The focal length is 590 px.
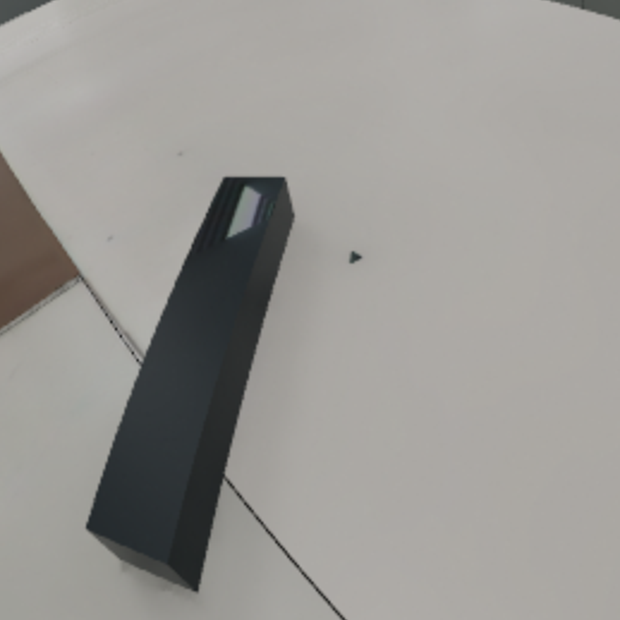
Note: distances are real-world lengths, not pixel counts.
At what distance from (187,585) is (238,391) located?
0.371 ft

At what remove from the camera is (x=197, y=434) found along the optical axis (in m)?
0.28

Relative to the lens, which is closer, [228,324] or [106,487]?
[106,487]

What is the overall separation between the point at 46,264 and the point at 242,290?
0.773ft

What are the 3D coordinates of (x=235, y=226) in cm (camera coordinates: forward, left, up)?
(39.4, 5.0, 5.6)

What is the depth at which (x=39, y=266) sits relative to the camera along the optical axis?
480mm

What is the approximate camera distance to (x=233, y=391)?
0.32m

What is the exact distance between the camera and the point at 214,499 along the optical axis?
28.3 cm

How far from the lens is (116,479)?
0.27 metres

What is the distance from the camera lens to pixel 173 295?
354mm

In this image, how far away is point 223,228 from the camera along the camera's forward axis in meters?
0.40

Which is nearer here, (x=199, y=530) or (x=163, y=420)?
(x=199, y=530)

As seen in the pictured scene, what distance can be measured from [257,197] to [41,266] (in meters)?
0.21

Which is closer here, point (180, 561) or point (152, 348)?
point (180, 561)

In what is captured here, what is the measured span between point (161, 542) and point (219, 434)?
0.234ft

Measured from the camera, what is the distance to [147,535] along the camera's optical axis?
0.24 m

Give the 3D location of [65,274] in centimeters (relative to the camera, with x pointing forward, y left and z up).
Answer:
(46.1, 20.0, 3.3)
